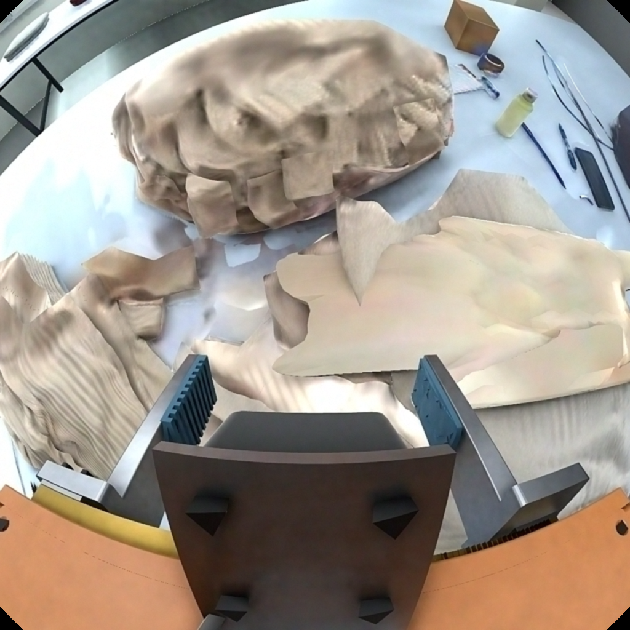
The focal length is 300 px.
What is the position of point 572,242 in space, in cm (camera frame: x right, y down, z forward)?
(28.6, -8.0, 23.4)

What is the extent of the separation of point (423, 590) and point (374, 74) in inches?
13.82

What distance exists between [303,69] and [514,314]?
29.4 centimetres

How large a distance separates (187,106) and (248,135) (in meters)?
0.067

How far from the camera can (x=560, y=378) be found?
19.4 centimetres

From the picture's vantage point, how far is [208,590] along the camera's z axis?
0.022 metres

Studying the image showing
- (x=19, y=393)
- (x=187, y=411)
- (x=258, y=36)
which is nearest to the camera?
(x=187, y=411)

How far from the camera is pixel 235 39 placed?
0.607 feet

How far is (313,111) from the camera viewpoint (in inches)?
9.07

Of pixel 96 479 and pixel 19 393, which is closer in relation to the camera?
pixel 96 479

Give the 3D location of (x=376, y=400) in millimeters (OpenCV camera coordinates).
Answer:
(53, 74, 245)

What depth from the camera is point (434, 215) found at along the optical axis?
0.270 metres

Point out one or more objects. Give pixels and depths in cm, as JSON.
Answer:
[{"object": "small brown carton", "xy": [470, 18], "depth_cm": 37.4}, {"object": "flat beige cloth", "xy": [477, 301], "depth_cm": 23.2}, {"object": "brown tape roll", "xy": [494, 64], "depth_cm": 43.2}, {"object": "black phone", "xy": [589, 159], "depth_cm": 43.8}]

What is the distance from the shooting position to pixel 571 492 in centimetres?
4.6

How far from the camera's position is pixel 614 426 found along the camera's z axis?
174 mm

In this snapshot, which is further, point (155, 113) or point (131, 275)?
point (131, 275)

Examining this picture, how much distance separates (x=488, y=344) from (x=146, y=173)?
38.5 cm

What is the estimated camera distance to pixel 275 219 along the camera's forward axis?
0.325m
